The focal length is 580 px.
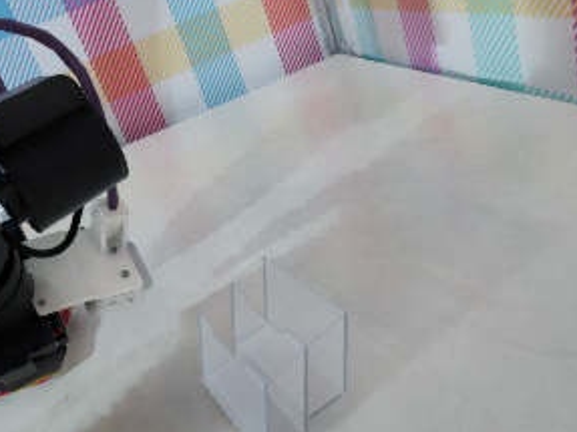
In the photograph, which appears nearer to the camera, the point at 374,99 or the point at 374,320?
the point at 374,320

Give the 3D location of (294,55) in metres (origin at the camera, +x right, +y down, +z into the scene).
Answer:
(0.010, -0.326, 1.185)

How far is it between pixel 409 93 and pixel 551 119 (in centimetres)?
23.6

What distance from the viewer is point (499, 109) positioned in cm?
68.0

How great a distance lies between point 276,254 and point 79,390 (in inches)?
8.32

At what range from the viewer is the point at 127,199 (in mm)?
805

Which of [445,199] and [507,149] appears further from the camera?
[507,149]

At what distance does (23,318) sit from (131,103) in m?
0.831

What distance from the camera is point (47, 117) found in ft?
0.931

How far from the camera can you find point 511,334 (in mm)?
379

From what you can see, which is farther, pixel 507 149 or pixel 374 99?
pixel 374 99

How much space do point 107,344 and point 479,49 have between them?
0.605 metres

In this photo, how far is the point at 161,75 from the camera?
1.106m

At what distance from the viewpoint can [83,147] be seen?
0.287 m

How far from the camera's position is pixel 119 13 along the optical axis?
1.041m

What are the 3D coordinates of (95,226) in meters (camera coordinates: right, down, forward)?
(-0.128, 0.007, 0.373)

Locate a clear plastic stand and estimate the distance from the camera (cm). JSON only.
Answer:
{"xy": [266, 390], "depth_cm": 32.2}

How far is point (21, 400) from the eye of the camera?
46.6cm
